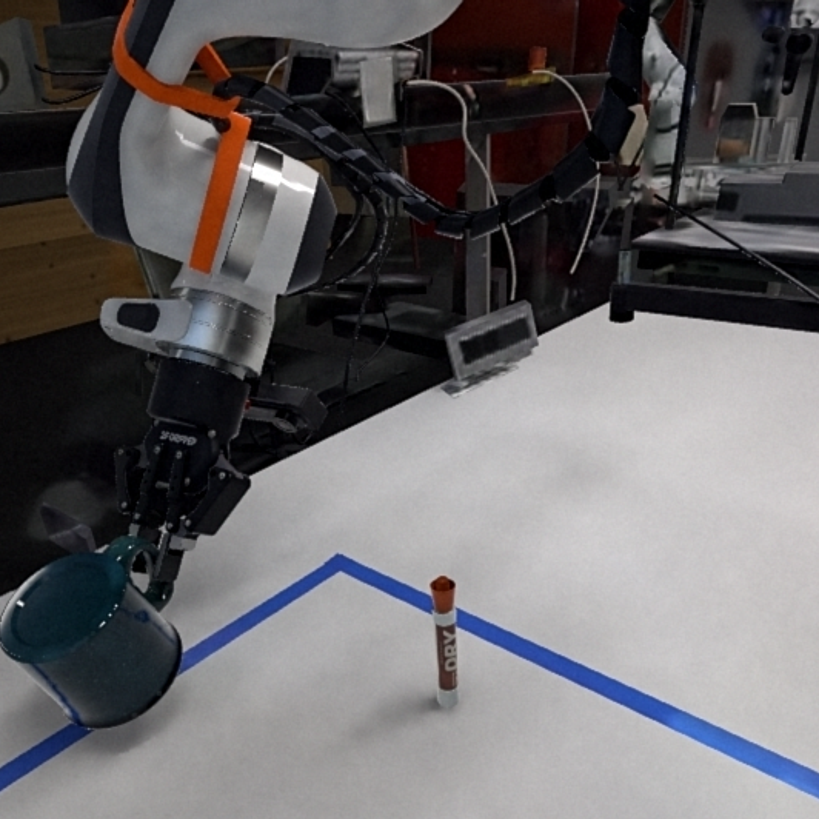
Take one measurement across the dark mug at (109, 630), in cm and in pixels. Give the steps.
Physical size ≈ 13.2 cm
Edge pixels: (47, 565), (167, 691)
Size in the image = sqrt((167 - 47)^2 + (691 - 565)^2) = 174 px
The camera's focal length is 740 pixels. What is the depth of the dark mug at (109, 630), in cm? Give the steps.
Depth = focal length * physical size / size in the image = 740 * 13.2 / 174 = 56.1 cm
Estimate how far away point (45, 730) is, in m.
0.609
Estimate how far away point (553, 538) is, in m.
0.820
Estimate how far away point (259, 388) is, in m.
0.639
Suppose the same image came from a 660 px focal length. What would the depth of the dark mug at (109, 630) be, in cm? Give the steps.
Depth = focal length * physical size / size in the image = 660 * 13.2 / 174 = 50.1 cm
